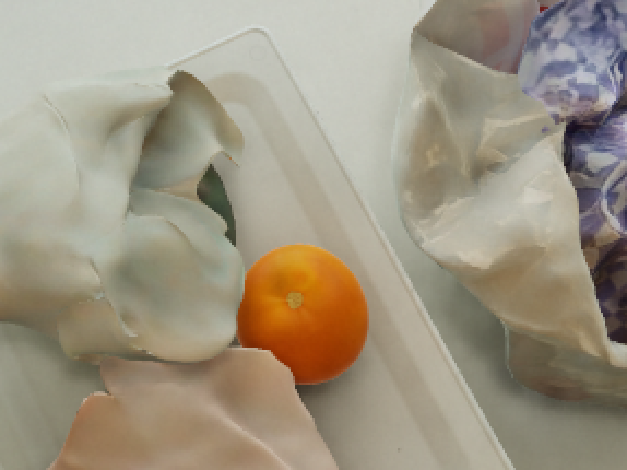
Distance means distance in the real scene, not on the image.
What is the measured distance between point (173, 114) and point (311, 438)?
0.667 feet

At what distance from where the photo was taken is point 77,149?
0.790 m

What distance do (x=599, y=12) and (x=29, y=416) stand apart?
442mm

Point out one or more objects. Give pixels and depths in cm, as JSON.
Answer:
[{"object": "white bag", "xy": [494, 165], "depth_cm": 91.3}, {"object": "light grey cloth", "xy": [27, 202], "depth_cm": 77.3}, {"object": "orange fruit", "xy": [293, 294], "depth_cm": 80.1}]

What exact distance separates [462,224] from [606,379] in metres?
0.141

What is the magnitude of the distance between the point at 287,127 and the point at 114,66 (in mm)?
249

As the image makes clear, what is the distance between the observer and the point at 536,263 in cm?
86.9

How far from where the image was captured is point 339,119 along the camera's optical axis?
1070 millimetres

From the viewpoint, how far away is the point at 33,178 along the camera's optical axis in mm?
778

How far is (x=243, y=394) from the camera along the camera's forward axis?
0.798 meters

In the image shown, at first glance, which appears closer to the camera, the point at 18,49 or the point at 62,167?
the point at 62,167

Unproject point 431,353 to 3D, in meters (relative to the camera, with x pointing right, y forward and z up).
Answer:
(0.068, 0.836, -0.068)

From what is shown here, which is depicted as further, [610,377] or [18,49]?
[18,49]

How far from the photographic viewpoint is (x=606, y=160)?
89.3 centimetres

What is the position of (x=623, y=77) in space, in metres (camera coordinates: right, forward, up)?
(0.198, 0.924, 0.100)

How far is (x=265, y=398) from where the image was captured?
2.619ft

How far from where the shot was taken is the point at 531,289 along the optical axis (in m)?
0.873
